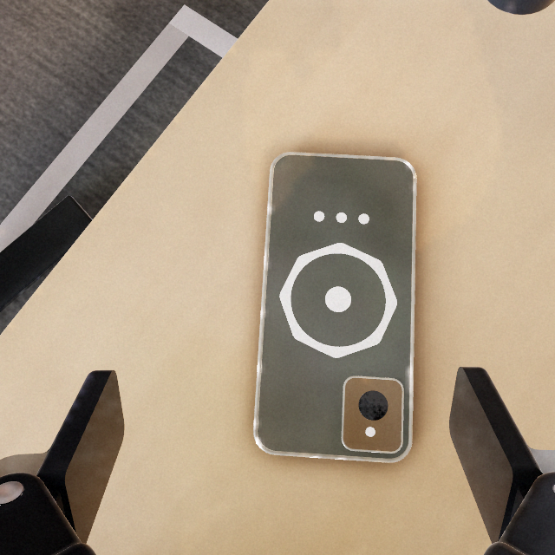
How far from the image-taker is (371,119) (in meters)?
0.303

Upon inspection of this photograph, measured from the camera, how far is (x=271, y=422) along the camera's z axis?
0.870ft

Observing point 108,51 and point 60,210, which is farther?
point 108,51

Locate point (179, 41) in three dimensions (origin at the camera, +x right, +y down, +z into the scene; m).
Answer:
(-0.192, -0.460, 1.110)

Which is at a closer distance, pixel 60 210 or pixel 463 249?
pixel 463 249

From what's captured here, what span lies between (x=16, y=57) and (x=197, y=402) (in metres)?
1.071

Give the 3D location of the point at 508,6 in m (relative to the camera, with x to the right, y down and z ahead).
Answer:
(0.068, -0.079, 0.167)

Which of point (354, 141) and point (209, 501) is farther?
point (354, 141)

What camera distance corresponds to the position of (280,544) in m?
0.266

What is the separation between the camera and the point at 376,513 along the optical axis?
0.268m

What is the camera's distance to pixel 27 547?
0.091m

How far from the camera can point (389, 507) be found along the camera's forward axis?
0.879 ft

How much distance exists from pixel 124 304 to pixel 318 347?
10.0 centimetres

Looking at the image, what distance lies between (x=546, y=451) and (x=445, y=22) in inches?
10.40

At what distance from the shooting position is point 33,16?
1123 mm

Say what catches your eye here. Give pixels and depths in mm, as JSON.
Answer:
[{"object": "grey phone", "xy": [336, 209], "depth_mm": 283}]

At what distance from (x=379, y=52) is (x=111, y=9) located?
0.988 metres

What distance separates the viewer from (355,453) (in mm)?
262
